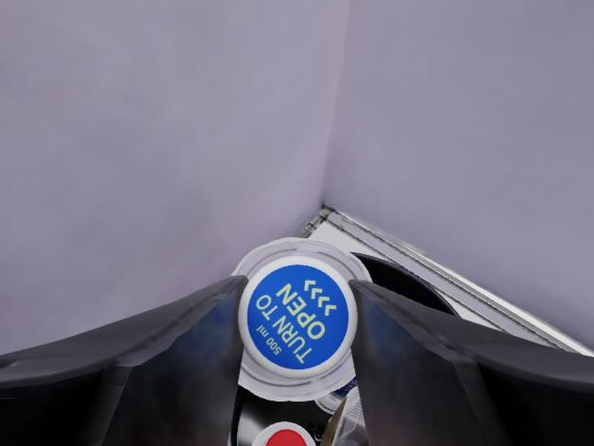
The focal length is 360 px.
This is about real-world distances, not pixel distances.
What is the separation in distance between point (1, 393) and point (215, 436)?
5.7 cm

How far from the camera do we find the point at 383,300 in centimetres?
7.5

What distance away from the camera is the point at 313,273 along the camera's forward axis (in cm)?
8.9

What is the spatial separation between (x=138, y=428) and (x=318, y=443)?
0.49m

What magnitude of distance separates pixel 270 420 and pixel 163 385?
485mm

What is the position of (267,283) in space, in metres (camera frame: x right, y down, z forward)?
(-0.007, 0.016, 0.089)

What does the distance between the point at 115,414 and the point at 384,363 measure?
4.9cm

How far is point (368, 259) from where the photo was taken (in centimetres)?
33.3

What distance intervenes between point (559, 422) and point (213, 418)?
5.9cm

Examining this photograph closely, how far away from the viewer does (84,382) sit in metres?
0.03

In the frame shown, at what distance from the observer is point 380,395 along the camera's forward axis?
7.2 centimetres

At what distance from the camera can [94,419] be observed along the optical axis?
0.104 feet

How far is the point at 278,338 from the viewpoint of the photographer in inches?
3.37

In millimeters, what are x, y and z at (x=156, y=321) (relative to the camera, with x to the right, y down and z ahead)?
(-22, 15, 55)

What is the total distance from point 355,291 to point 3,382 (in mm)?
77

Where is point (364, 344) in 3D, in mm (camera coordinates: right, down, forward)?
(16, 29, 84)

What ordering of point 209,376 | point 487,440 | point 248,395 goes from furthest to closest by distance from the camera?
point 248,395
point 209,376
point 487,440

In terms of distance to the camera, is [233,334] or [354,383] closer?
[233,334]

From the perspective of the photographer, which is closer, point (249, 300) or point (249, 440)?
point (249, 300)

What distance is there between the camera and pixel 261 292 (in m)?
0.09

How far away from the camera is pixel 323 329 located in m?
0.09

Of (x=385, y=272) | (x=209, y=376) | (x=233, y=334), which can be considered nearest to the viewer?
(x=209, y=376)
